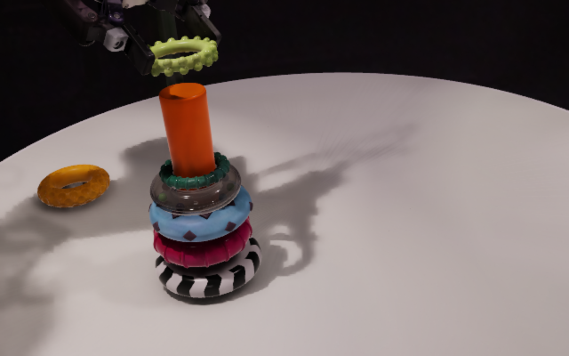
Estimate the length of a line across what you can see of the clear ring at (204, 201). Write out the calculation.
Physical size ≈ 8.0 cm
Edge pixels: (151, 197), (240, 186)
Apparent size = √((240 - 151)² + (197 - 186)²) = 90 px
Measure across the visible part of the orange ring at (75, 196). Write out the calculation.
Physical size ≈ 8.7 cm
Edge pixels: (37, 195), (109, 177)
Apparent size = √((109 - 37)² + (195 - 177)²) = 74 px
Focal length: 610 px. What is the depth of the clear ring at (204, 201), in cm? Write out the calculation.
Depth = focal length · physical size / apparent size = 610 · 8.0 / 90 = 54.2 cm
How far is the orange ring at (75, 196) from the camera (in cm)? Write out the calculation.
Depth = focal length · physical size / apparent size = 610 · 8.7 / 74 = 71.7 cm
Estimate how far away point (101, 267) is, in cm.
63.0
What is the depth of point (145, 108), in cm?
101.9
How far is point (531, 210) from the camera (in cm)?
66.8
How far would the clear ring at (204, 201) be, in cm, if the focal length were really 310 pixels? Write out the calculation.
Depth = focal length · physical size / apparent size = 310 · 8.0 / 90 = 27.6 cm
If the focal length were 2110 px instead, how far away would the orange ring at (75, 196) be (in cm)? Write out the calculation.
Depth = focal length · physical size / apparent size = 2110 · 8.7 / 74 = 248.1 cm
